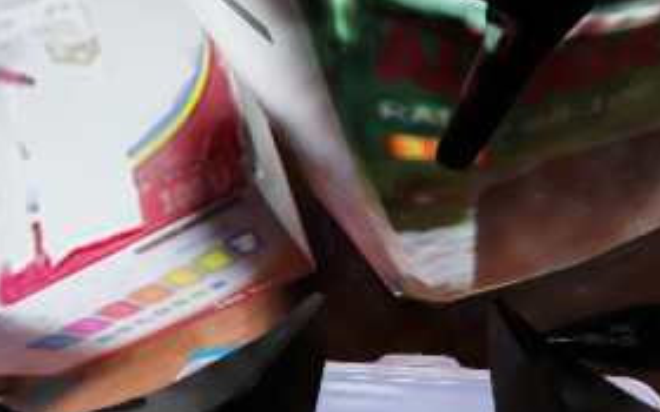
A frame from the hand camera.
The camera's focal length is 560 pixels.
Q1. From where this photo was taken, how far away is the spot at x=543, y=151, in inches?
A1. 3

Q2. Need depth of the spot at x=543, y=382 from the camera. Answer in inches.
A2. 3

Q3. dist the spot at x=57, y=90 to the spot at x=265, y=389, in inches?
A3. 4

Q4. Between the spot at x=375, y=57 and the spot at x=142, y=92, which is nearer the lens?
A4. spot at x=375, y=57

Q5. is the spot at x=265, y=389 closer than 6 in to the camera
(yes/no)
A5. yes

